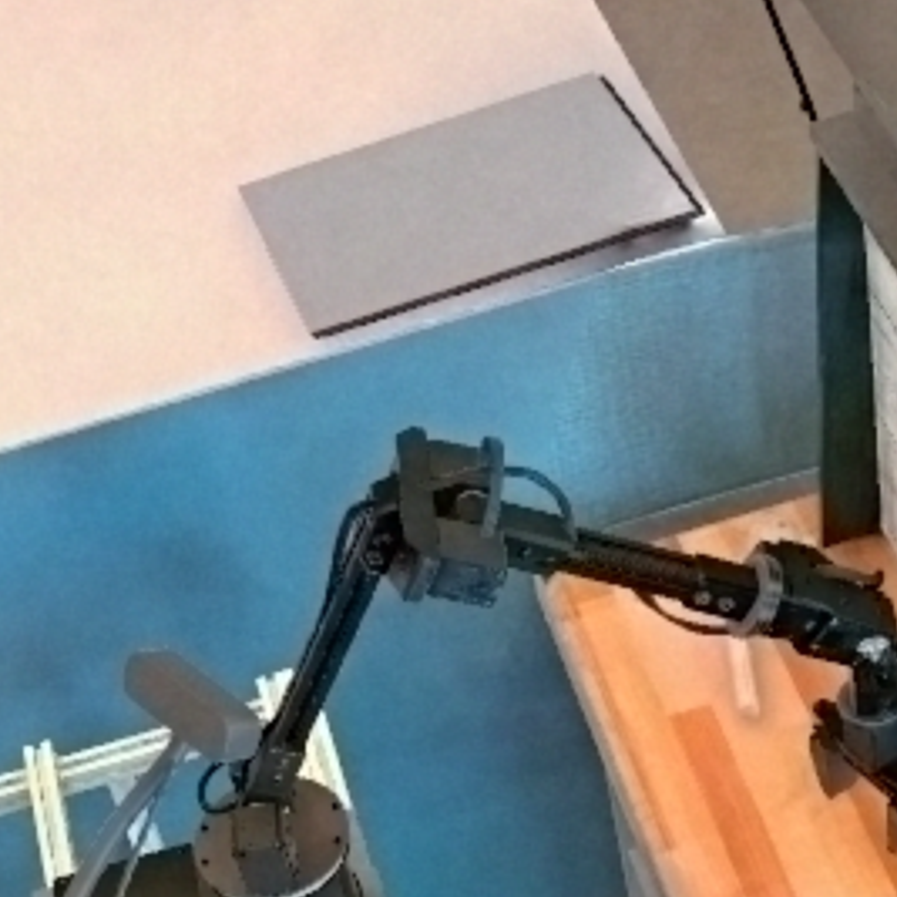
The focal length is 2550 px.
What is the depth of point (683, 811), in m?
1.735
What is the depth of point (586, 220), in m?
1.912
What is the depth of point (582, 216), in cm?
191.6
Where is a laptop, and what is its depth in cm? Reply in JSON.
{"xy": [475, 173], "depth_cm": 198.5}
